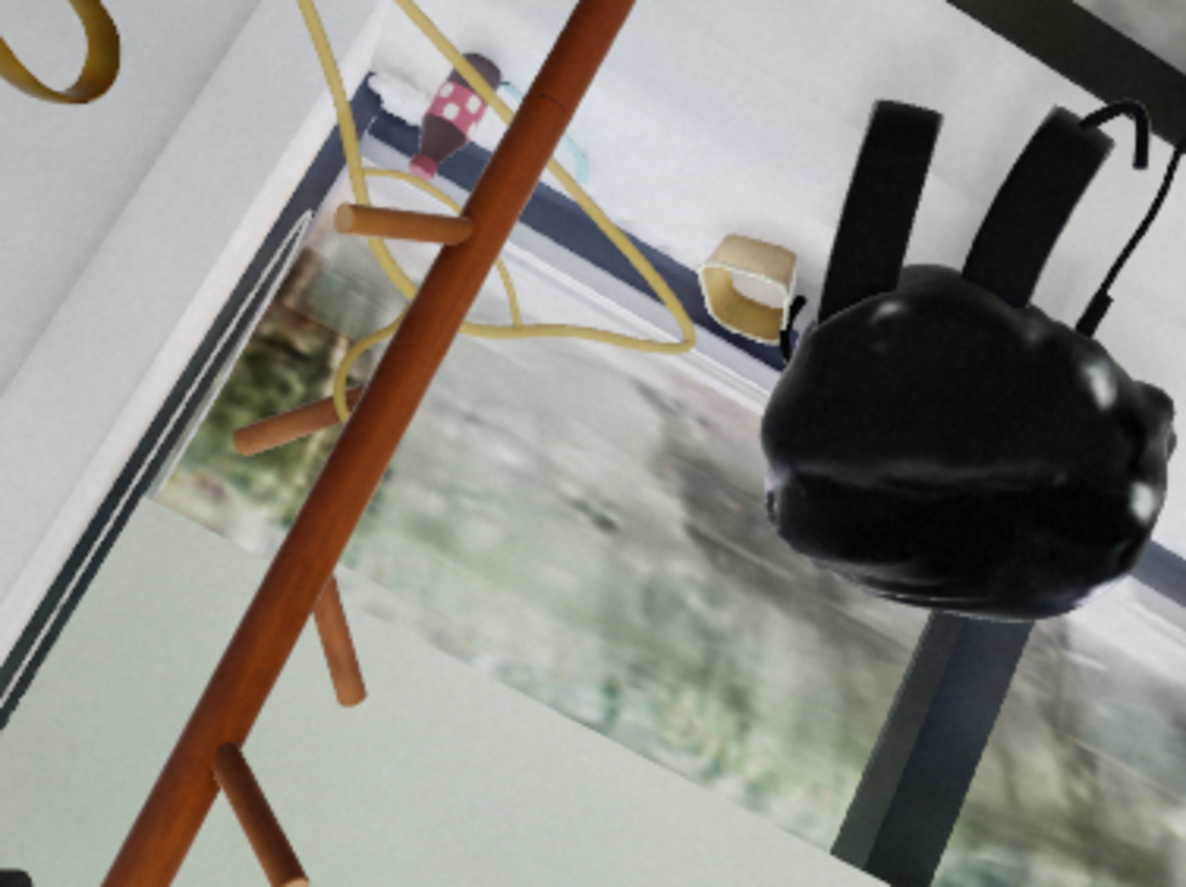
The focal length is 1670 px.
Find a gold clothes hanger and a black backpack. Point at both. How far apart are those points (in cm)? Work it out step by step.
Gold clothes hanger: at (99, 51), depth ≈ 57.9 cm
Black backpack: at (998, 476), depth ≈ 155.2 cm
Gap across the image ≈ 51.8 cm
Depth gap = 155.2 - 57.9 = 97.3 cm
Distance = sqrt(gap across the image^2 + depth gap^2) = sqrt(51.8^2 + 97.3^2) = 110.2 cm
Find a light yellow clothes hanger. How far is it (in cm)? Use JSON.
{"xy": [316, 39], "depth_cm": 93.5}
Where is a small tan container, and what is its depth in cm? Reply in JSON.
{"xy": [762, 275], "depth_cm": 173.9}
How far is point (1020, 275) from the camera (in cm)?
162.3
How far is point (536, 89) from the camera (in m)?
1.018
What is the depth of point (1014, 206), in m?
1.626
